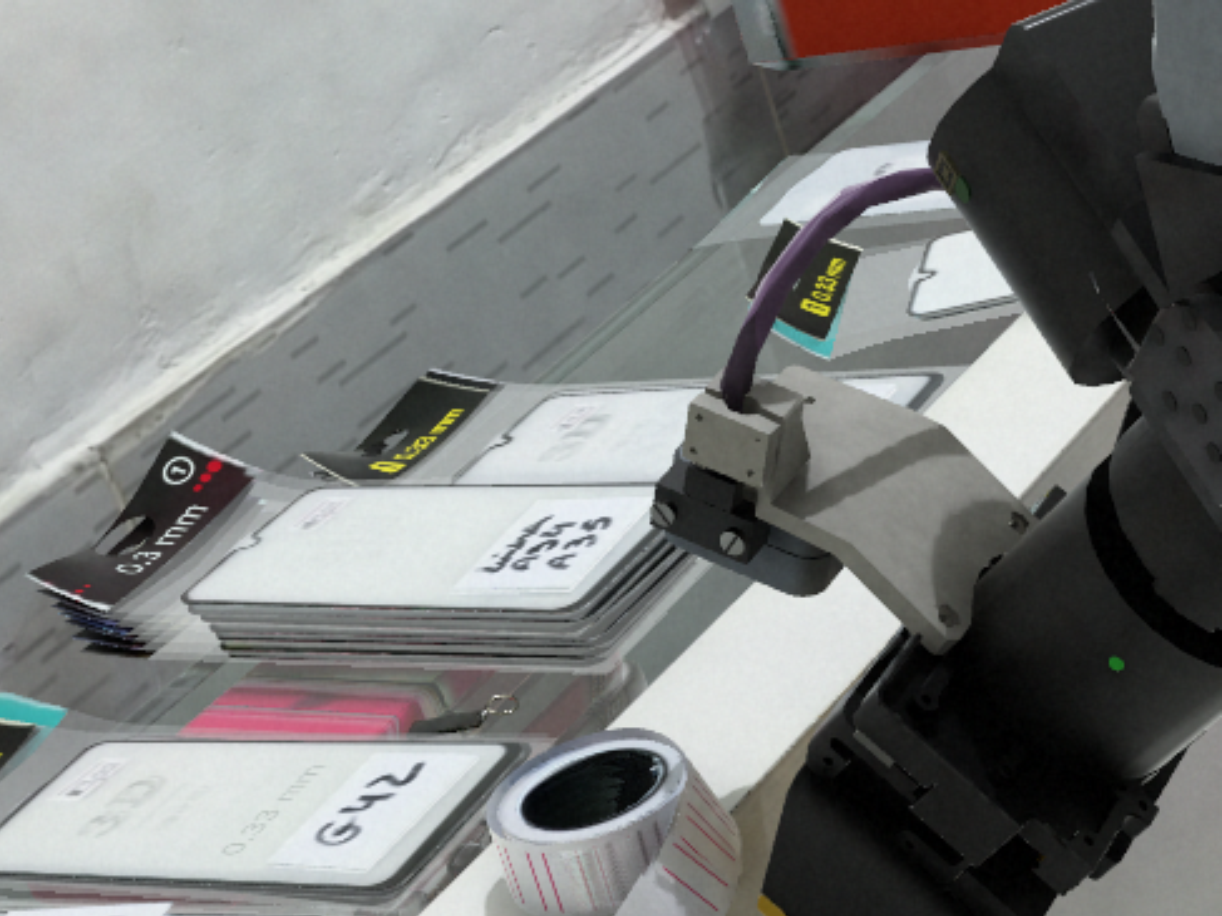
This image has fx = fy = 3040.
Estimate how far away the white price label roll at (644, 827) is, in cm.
73.6
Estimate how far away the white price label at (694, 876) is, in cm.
72.5
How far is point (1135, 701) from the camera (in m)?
0.635
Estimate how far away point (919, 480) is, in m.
0.680
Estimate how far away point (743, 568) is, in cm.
69.3
